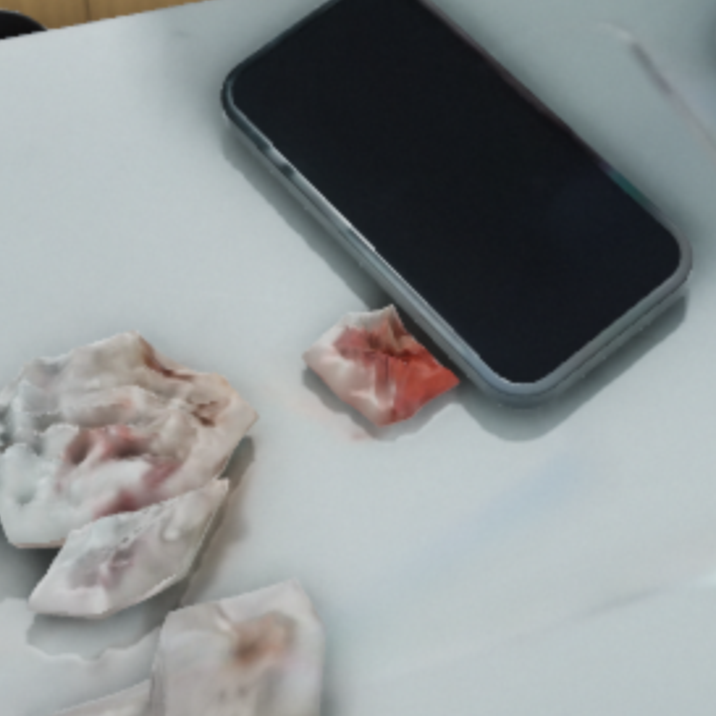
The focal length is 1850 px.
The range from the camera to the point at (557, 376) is 54.6 cm.
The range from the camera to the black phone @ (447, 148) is 58.1 cm.
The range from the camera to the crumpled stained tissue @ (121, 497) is 52.8 cm.
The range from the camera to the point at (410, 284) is 56.2 cm.
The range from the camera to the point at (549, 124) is 58.2 cm.
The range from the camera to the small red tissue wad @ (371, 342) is 55.5 cm.
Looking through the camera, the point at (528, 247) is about 56.4 cm away.
